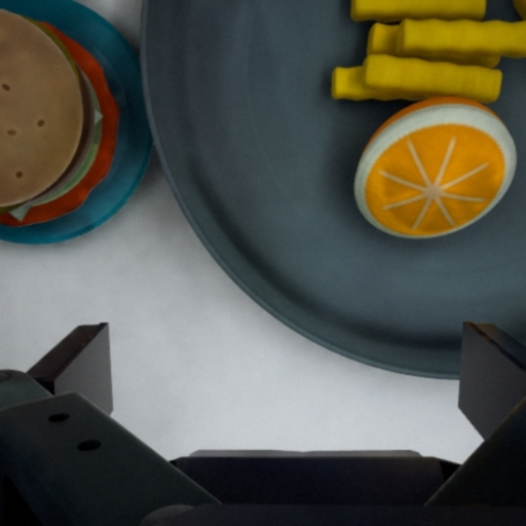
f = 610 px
closest to claw, the yellow toy fry near x=456, y=35 or the point at x=487, y=208 = point at x=487, y=208
L/R of the point at x=435, y=274 w.r.t. gripper = right
remaining stroke from fingertips to the point at x=67, y=276 (centimeters) = 11.6
the point at x=435, y=274 along-axis distance ahead of gripper (centimeters) = 11.2
left or right from the gripper to the point at x=67, y=276 = left
